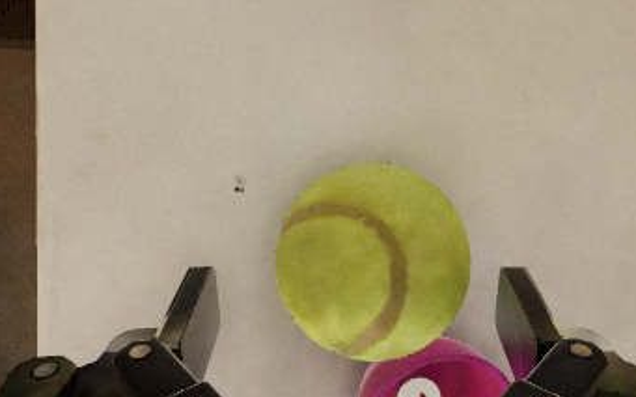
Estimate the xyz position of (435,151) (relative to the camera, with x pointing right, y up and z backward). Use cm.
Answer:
(4.5, 1.8, -22.3)

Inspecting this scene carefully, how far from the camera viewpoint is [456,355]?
0.203 meters

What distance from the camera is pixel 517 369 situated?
0.519 ft

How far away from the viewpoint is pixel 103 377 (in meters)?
0.139

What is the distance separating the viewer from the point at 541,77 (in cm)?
22.2

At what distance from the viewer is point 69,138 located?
0.663 feet

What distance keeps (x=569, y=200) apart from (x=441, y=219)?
92 mm

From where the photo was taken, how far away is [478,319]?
0.241 metres

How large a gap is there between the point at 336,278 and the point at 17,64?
1.213 meters

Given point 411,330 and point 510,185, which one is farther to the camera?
point 510,185

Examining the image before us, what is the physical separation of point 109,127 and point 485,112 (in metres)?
0.137

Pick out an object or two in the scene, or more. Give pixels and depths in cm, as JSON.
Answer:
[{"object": "green ball", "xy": [407, 271], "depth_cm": 16.4}]

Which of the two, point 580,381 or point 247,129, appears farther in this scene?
point 247,129

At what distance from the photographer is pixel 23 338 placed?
1.305m

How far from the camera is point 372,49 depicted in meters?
0.210

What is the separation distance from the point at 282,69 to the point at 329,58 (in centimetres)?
1.7

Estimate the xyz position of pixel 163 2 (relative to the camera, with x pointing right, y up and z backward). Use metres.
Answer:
(-0.051, 0.065, -0.197)

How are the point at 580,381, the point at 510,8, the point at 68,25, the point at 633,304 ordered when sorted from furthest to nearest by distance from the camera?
the point at 633,304
the point at 510,8
the point at 68,25
the point at 580,381
